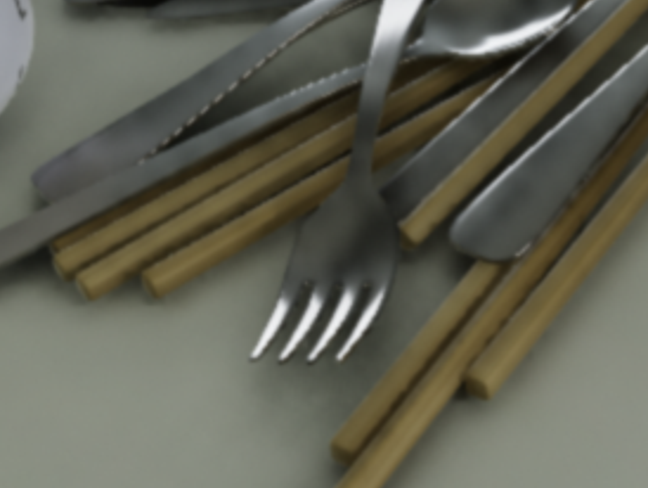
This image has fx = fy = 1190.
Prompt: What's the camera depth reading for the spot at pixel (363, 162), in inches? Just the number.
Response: 10.8

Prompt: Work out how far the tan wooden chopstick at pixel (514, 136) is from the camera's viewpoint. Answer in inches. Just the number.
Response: 11.1

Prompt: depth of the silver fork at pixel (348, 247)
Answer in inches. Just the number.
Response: 10.4

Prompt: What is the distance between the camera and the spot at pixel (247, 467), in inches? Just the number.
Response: 9.1

